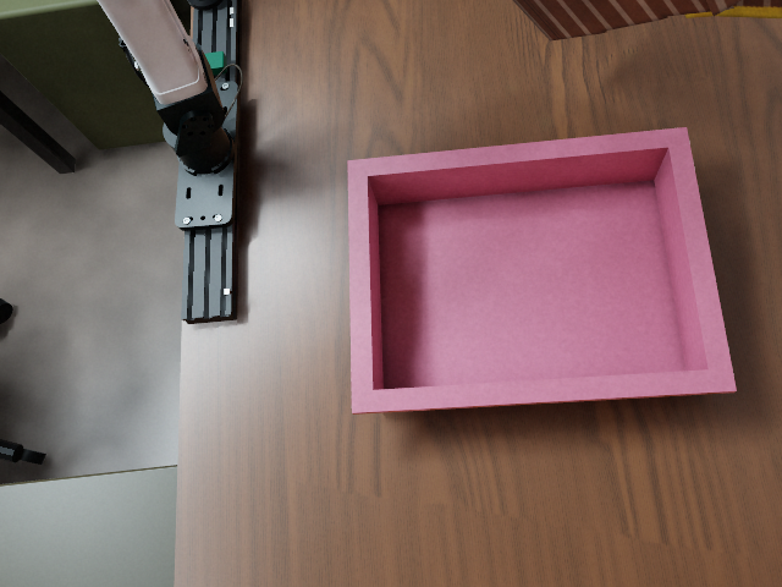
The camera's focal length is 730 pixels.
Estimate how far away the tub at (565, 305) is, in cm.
73.4
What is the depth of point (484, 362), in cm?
79.9
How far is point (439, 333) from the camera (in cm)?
81.6
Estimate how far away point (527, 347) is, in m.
0.797
